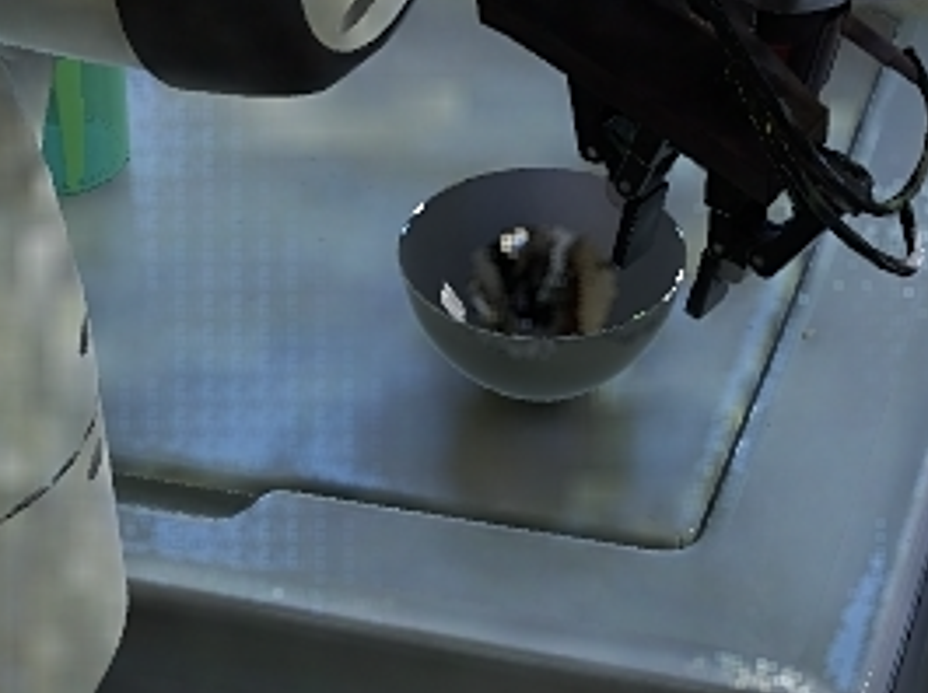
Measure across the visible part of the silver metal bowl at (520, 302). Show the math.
Actual size ~ 11.8 cm
Edges: (403, 283), (682, 283)
Size in pixels = 682 - 403 = 279 px
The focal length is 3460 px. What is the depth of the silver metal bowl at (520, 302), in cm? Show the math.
Distance from the camera = focal length * actual size / size in pixels = 3460 * 11.8 / 279 = 146.3 cm
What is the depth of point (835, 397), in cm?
148.1
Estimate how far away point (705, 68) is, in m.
1.227
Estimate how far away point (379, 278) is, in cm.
154.0
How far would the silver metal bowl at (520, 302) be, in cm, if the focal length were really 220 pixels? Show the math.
Distance from the camera = focal length * actual size / size in pixels = 220 * 11.8 / 279 = 9.3 cm
